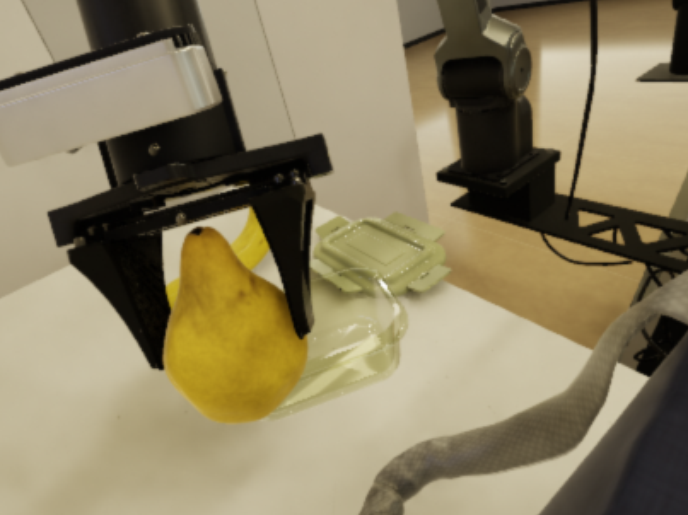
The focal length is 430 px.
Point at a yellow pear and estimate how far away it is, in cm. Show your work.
Position in the image: (250, 335)
Endpoints: (177, 292), (287, 395)
Apparent span = √((287 - 177)² + (395 - 292)²) = 151 px
Actual span ≈ 7.3 cm
Depth = focal length · actual span / apparent span = 430 · 7.3 / 151 = 20.8 cm
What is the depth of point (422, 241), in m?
0.440
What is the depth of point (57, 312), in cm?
52.1
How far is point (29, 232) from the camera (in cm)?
79.8
